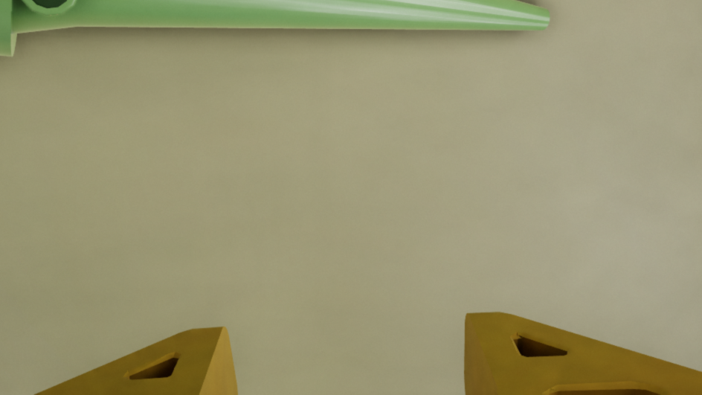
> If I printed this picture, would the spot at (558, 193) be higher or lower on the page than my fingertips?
The spot at (558, 193) is higher in the picture.
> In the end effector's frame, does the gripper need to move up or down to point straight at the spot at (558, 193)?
You'd move down.
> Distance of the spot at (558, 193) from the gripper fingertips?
Something like 0.073 metres.
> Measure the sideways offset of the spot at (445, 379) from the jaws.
Looks like 0.025 metres right.
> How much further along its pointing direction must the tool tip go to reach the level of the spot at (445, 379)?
0.053 metres from the fingertips.
